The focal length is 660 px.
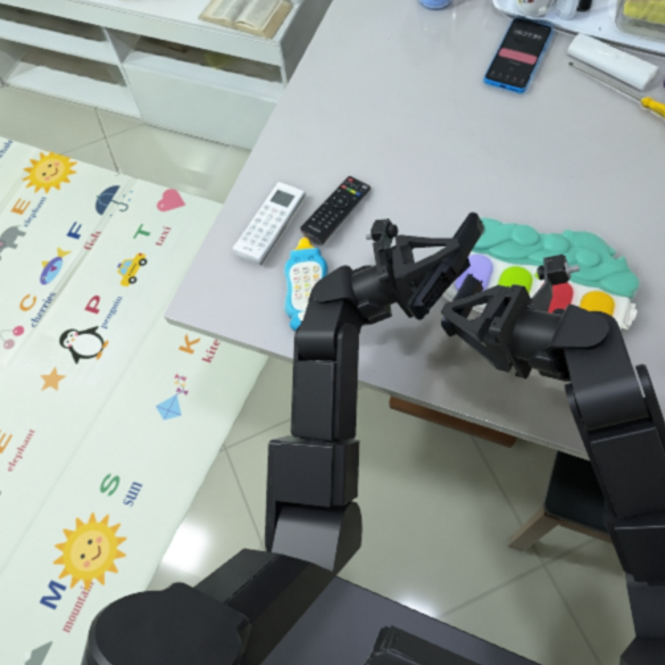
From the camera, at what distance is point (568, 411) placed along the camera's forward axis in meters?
0.93

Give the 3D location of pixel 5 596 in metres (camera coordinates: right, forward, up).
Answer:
(-0.810, 1.642, -0.656)

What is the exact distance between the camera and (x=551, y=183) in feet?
3.62

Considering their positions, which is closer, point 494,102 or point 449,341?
point 449,341

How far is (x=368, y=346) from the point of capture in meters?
1.00

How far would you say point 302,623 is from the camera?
1333 mm

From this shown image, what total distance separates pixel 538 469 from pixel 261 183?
1032mm

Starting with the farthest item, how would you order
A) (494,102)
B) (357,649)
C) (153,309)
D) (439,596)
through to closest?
(153,309) → (439,596) → (357,649) → (494,102)

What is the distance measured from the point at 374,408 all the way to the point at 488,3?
99.8 cm

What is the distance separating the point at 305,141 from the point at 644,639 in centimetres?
91.4

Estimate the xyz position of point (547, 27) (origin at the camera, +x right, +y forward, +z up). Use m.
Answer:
(0.406, 1.247, 0.576)

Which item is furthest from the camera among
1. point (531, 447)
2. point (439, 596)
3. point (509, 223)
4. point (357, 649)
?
point (531, 447)

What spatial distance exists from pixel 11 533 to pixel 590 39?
1.75m

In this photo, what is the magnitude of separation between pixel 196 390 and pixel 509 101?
3.658 ft

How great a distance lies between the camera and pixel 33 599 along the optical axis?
5.359 feet

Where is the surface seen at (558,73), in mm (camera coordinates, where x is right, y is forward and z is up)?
(414, 1208, 474)

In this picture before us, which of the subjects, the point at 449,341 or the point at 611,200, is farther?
the point at 611,200

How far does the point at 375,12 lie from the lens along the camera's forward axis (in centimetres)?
131.6

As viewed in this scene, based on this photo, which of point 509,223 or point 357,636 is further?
point 357,636

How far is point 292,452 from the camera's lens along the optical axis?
84.1 cm

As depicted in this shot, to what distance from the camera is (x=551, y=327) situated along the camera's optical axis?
68.8 cm

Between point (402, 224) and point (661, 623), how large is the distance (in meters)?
0.67

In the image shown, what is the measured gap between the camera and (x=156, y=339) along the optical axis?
192.1 centimetres
